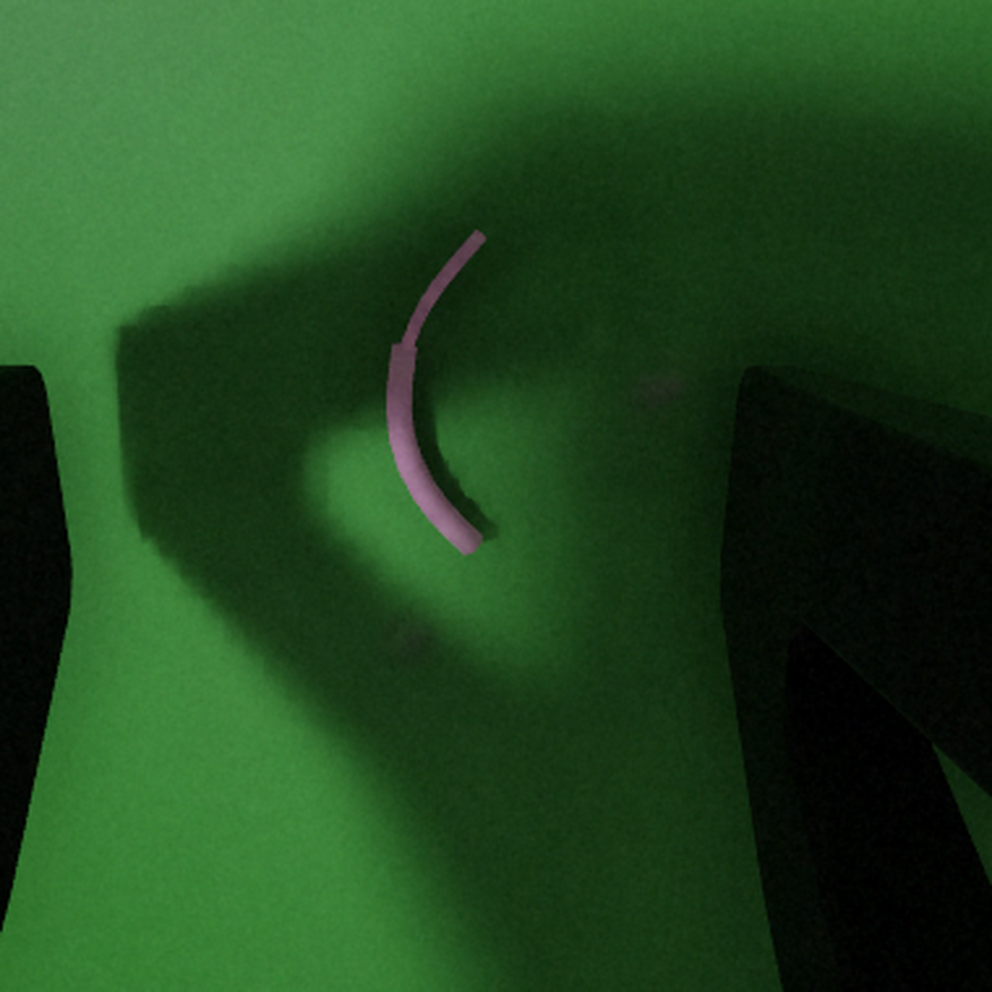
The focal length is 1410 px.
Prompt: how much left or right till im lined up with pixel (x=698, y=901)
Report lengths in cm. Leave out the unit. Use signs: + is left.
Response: -2.1

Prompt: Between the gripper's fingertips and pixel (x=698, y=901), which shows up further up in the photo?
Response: The gripper's fingertips.

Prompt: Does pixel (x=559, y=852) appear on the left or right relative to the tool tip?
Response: right

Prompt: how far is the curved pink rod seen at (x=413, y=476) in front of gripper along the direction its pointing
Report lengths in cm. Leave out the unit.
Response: 0.5

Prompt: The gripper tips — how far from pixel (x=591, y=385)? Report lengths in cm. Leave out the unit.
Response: 1.3

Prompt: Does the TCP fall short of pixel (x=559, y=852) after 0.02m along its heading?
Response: Nope.

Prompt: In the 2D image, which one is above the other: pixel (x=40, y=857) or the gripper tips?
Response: The gripper tips.

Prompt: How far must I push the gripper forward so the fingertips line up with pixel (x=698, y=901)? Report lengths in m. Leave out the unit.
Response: 0.007

